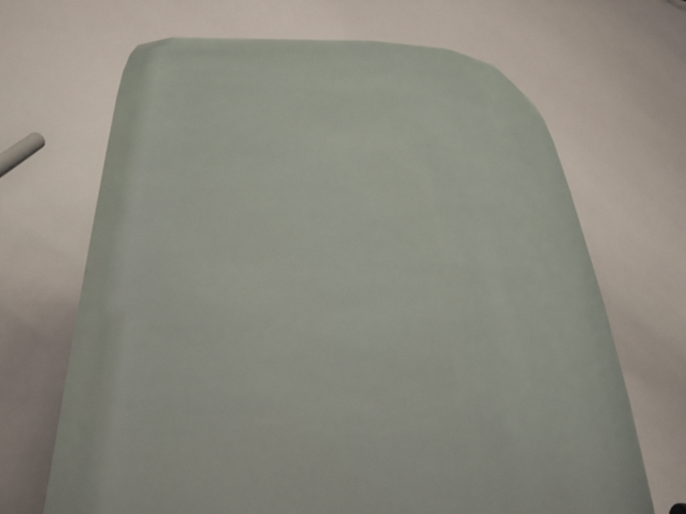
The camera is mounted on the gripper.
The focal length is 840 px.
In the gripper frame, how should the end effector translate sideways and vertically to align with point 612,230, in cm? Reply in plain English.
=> To center point 612,230 on the tool axis, the gripper moves 15.1 cm right and 1.9 cm down.
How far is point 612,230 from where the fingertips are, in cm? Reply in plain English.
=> Measured from the fingertips, point 612,230 is 36.1 cm away.
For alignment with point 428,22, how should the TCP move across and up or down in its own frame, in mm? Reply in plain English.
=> The alignment correction needed for point 428,22 in gripper coordinates is 59 mm right and 91 mm up.
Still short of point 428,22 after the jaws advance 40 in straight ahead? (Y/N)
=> N
